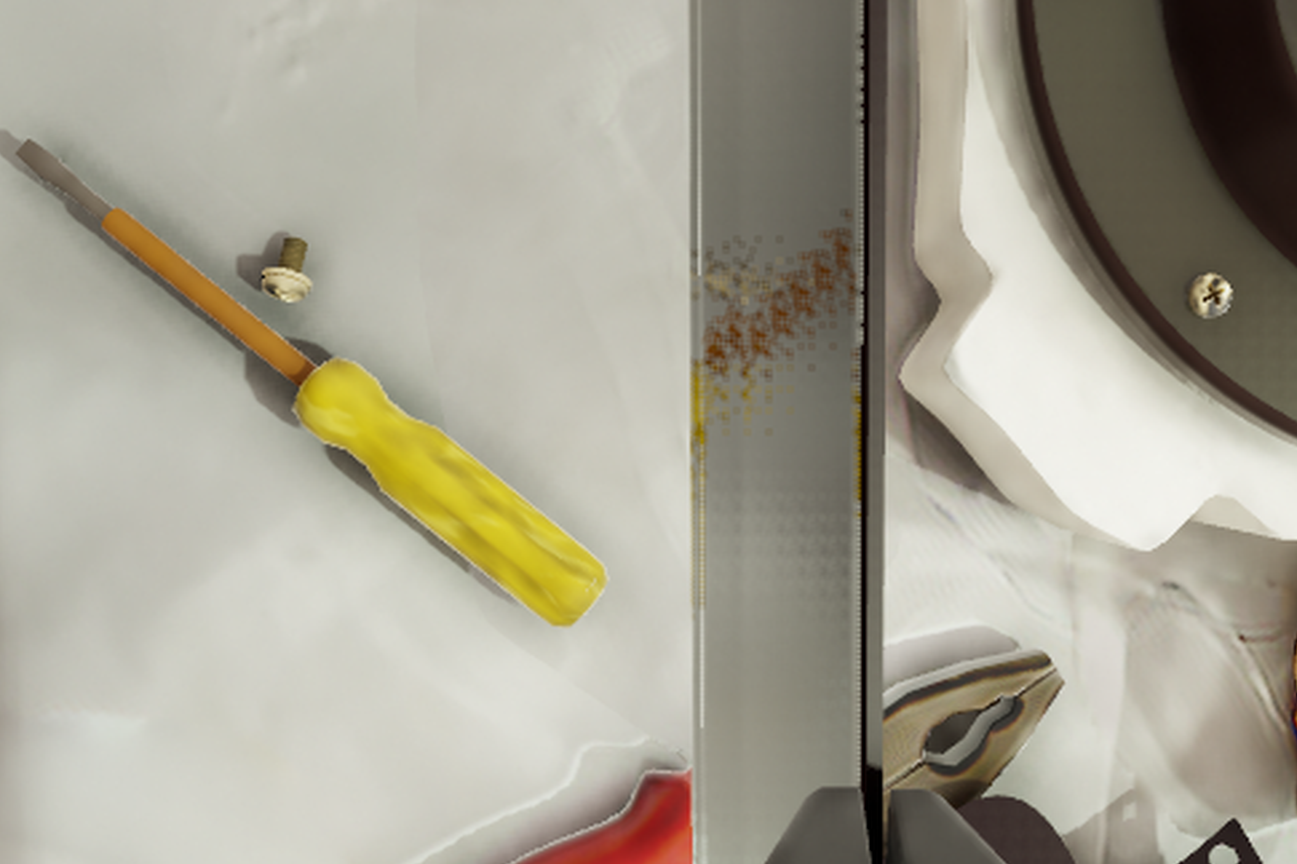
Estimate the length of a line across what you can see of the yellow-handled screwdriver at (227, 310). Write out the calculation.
Physical size ≈ 14.8 cm
Endpoints: (23, 144), (591, 607)
Size in pixels = √((591 - 23)² + (607 - 144)²) = 733 px
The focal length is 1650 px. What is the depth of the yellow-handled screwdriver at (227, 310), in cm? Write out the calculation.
Depth = focal length · physical size / size in pixels = 1650 · 14.8 / 733 = 33.3 cm
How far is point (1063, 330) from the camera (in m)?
0.314
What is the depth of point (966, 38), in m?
0.311
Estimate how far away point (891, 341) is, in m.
0.368
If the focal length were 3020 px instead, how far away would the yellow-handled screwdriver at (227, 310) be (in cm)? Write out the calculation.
Depth = focal length · physical size / size in pixels = 3020 · 14.8 / 733 = 61.0 cm
